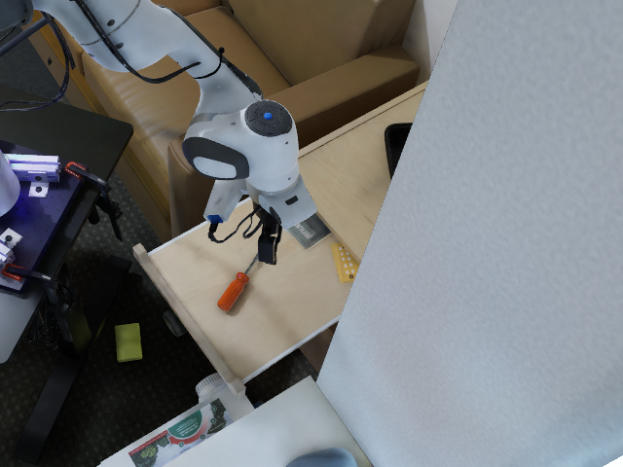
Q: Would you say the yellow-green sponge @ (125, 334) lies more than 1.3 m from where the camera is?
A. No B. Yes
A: B.
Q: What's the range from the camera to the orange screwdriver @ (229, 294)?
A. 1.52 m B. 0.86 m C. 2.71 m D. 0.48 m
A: A.
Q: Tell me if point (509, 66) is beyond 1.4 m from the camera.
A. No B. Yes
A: A.
